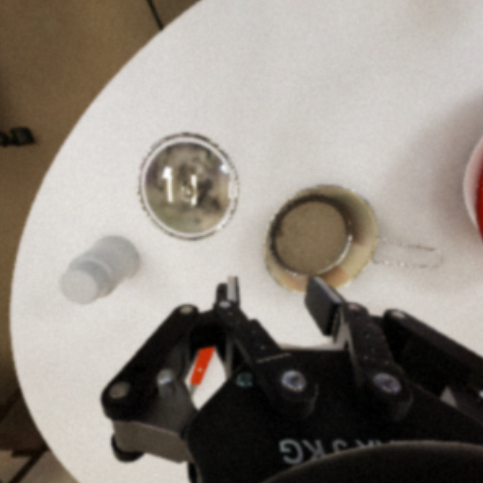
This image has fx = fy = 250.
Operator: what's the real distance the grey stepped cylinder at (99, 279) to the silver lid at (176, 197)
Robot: Close to 9.4 cm.
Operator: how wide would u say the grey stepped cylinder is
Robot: roughly 3.7 cm
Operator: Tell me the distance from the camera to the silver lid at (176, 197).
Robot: Approximately 21.8 cm.
